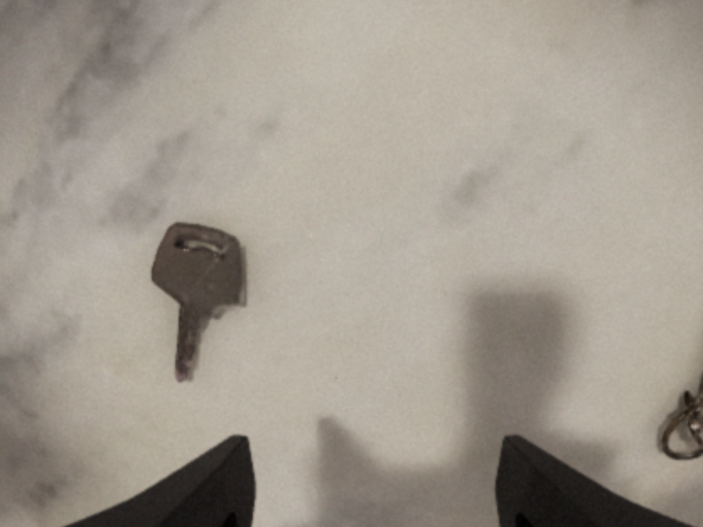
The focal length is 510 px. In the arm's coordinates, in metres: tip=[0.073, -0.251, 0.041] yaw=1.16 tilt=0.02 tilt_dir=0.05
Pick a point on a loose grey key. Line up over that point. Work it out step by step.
Loose grey key: pixel (203, 293)
Where the gripper would land: (373, 348)
Error right in the picture ≈ -0.042 m
Error up in the picture ≈ 0.017 m
Picture right, in the arm's axes = (cos(yaw), sin(yaw)) = (cos(1.16), sin(1.16)) = (0.399, 0.917)
Picture up, in the arm's axes = (-sin(yaw), cos(yaw)) = (-0.917, 0.399)
Move = error right · picture right + error up · picture up = -0.042 · (0.399, 0.917) + 0.017 · (-0.917, 0.399) = (-0.032, -0.032) m
New position = tip + move = (0.073, -0.251) + (-0.032, -0.032) = (0.041, -0.283) m
Distance to move = √((-0.032)² + (-0.032)²) = 0.045 m
Lined up before the move (within 0.02 m)? 0.045 ≥ 0.02, so no
